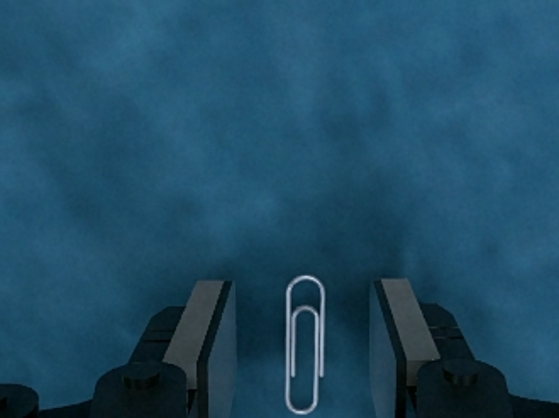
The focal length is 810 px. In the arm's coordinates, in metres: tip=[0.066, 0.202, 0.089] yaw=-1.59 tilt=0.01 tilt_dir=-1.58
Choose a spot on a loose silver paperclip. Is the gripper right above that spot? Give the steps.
Loose silver paperclip: pixel (322, 341)
Where the gripper would land: (302, 320)
Error right in the image ≈ 0.004 m
Error up in the image ≈ -0.004 m
Image right, in the arm's axes = (cos(yaw), sin(yaw)) = (cos(-1.59), sin(-1.59)) = (-0.019, -1.000)
Image up, in the arm's axes = (-sin(yaw), cos(yaw)) = (1.000, -0.019)
Move = error right × image right + error up × image up = 0.004 × (-0.019, -1.000) + (-0.004) × (1.000, -0.019) = (-0.004, -0.004) m
Goal = tip + move = (0.066, 0.202) + (-0.004, -0.004) = (0.062, 0.198) m
Length of the move = √((-0.004)² + (-0.004)²) = 0.006 m
Lined up (within 0.02 m)? 0.006 < 0.02, so yes
